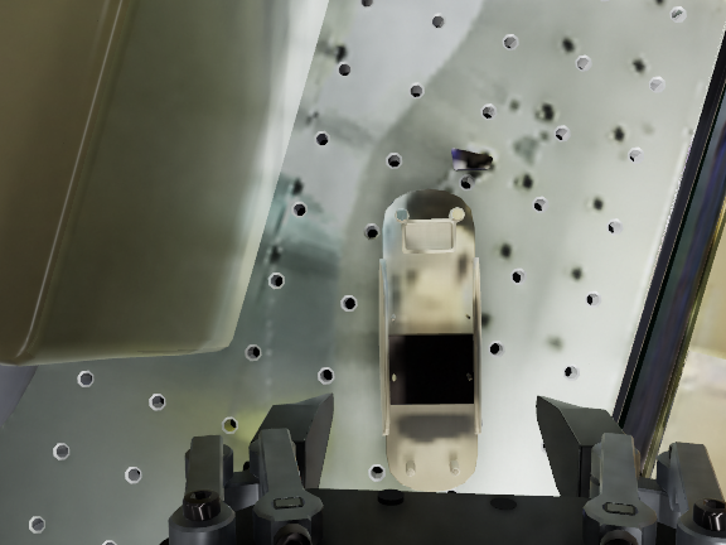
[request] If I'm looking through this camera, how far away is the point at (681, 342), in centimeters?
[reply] 28.2 centimeters
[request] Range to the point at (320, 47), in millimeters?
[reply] 260 millimeters
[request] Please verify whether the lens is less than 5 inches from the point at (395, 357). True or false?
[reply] false
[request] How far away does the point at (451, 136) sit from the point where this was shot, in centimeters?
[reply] 25.5 centimeters
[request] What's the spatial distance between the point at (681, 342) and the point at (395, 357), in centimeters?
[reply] 11.9 centimeters
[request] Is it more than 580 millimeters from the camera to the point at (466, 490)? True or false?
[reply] false
